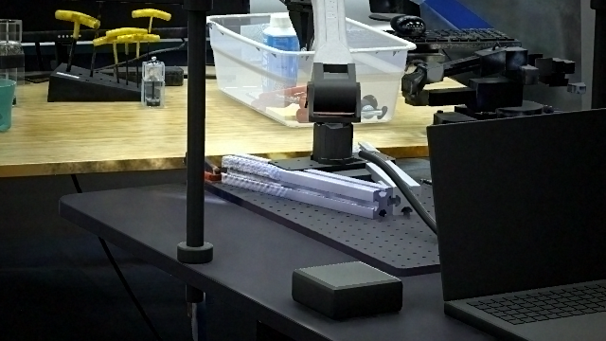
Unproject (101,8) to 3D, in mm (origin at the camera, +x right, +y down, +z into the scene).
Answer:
(-364, -292, 4464)

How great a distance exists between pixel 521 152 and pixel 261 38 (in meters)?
1.379

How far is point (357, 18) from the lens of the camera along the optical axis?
17.941 ft

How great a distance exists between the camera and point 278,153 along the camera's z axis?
4110mm

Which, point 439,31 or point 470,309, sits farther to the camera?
point 439,31

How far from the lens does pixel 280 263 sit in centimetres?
348.1

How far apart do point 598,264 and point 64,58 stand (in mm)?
1626

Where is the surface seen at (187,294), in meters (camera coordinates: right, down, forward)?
(-0.163, 0.175, 3.494)

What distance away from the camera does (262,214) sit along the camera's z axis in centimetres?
375.2

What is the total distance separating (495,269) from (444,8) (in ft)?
6.443

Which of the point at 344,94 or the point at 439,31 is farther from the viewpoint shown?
the point at 439,31

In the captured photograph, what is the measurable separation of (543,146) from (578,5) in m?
2.013

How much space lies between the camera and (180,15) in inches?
185.15

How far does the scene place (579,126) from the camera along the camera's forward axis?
334.8cm

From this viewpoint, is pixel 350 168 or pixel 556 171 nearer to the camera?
pixel 556 171

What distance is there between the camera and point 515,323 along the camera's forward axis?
313.9 centimetres

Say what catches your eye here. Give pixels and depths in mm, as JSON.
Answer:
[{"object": "mouse", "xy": [414, 24], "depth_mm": 4827}, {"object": "yellow hex key", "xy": [99, 42], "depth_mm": 4471}, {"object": "small computer", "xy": [319, 287], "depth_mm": 3217}, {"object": "small clear container", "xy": [152, 83], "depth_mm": 4412}, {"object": "black hex key stand", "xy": [68, 91], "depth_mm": 4444}]

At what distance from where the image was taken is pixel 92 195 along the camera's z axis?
386.4 cm
